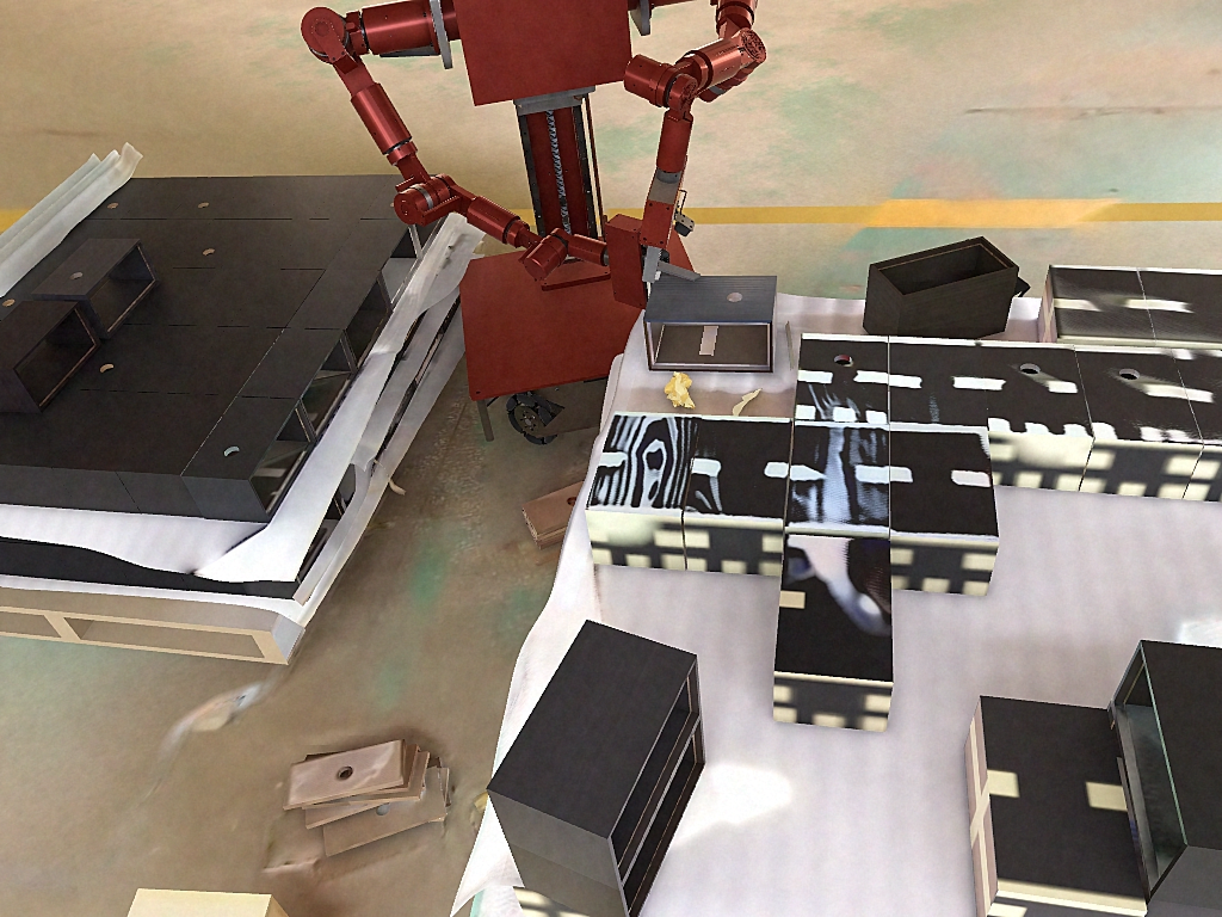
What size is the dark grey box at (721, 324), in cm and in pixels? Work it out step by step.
True size: about 22.4 cm
Edges: (643, 324), (776, 324)
Size in pixels = 776 - 643 = 133 px
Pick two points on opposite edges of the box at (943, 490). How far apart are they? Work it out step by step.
True size: about 24.2 cm
Edges: (942, 592), (944, 425)
Size in pixels = sqrt((944 - 942)^2 + (592 - 425)^2) = 167 px
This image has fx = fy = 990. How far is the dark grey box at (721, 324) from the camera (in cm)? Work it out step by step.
Distance from the camera = focal length * true size / size in pixels = 990 * 22.4 / 133 = 166.7 cm
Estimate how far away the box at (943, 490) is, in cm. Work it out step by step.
Distance from the camera = focal length * true size / size in pixels = 990 * 24.2 / 167 = 143.5 cm
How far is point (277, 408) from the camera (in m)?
1.827
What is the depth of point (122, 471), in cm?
174.2
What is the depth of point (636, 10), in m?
1.819
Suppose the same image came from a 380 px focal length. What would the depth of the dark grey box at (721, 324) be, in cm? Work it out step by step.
Distance from the camera = focal length * true size / size in pixels = 380 * 22.4 / 133 = 64.0 cm
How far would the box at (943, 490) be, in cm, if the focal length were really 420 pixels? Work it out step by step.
Distance from the camera = focal length * true size / size in pixels = 420 * 24.2 / 167 = 60.9 cm
